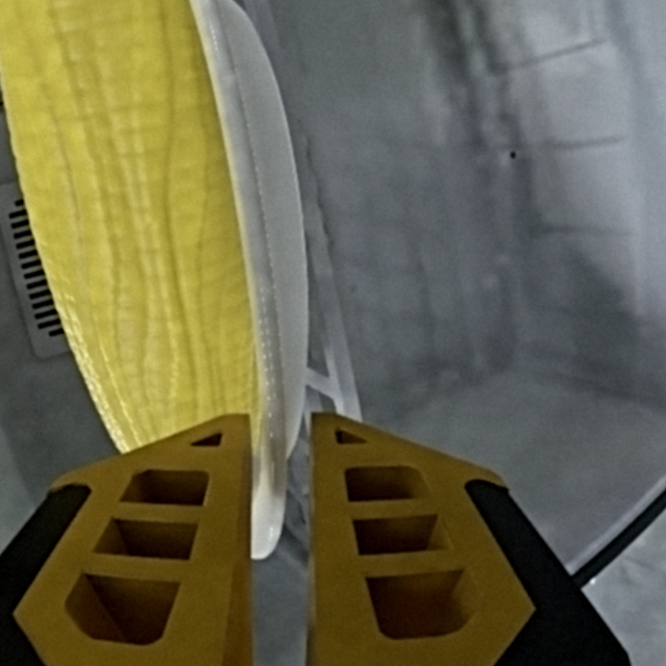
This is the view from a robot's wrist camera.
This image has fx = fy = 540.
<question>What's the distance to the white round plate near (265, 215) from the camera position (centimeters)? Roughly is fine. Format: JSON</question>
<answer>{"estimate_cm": 8}</answer>
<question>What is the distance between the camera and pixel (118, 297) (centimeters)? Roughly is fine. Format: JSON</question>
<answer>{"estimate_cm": 10}</answer>
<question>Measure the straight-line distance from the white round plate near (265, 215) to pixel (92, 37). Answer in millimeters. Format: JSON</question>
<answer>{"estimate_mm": 42}</answer>
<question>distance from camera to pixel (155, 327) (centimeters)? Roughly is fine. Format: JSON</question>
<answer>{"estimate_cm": 11}</answer>
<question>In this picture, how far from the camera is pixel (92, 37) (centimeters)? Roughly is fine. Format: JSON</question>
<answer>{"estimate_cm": 7}</answer>
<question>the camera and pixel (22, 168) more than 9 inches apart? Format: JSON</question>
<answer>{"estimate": false}</answer>
